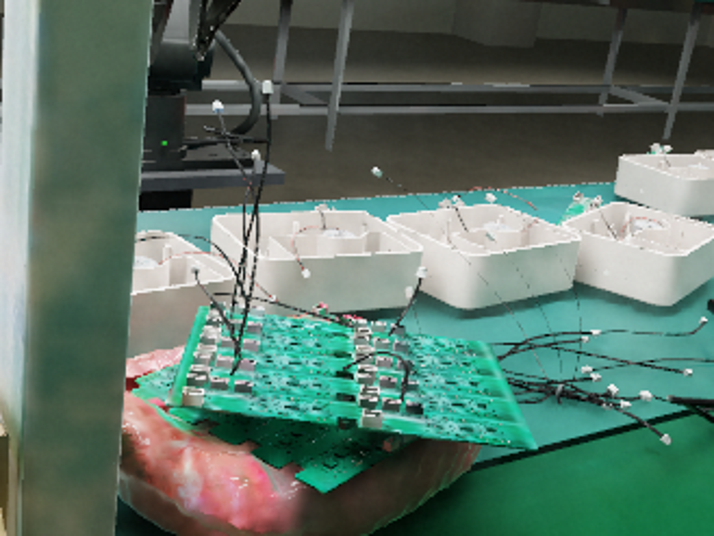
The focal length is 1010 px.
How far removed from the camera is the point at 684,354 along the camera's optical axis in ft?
2.21

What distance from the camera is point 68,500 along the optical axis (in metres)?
0.37

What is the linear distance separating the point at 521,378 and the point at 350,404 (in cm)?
21.0

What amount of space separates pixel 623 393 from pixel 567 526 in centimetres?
14.2

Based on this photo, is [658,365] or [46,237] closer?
[46,237]

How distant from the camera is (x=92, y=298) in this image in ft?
1.14

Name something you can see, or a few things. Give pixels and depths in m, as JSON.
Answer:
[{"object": "white plastic housing", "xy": [663, 276], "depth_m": 0.734}]

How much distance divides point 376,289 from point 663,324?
0.21m

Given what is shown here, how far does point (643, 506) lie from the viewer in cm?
50.9

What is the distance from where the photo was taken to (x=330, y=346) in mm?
485

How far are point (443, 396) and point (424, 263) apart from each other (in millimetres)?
266

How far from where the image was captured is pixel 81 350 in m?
0.35

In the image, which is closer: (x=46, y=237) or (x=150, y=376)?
(x=46, y=237)

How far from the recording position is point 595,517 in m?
0.49

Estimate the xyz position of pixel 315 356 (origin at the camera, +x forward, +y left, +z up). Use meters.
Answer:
(0.469, 0.019, -0.041)

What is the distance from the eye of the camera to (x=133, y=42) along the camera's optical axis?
1.043 feet

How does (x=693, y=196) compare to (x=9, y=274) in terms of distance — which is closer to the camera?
(x=9, y=274)

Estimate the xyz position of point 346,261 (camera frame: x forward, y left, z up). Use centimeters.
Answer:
(64.5, 0.7, 0.4)
